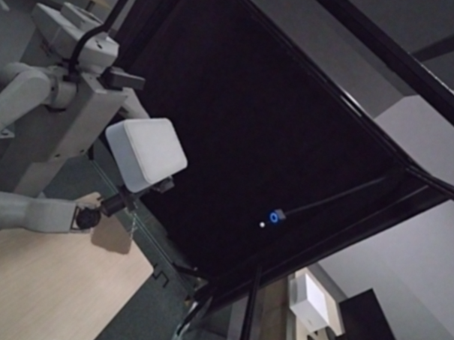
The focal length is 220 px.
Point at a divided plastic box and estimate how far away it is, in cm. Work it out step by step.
Location: (146, 159)
Endpoints: (134, 119), (159, 180)
Span in the image = √((159 − 134)² + (180 − 119)²) = 66 px
Actual span ≈ 22.2 cm
Distance = focal length × actual span / span in the image = 220 × 22.2 / 66 = 74.0 cm
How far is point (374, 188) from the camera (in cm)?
144.2
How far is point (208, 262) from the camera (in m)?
2.254
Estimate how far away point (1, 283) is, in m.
0.839
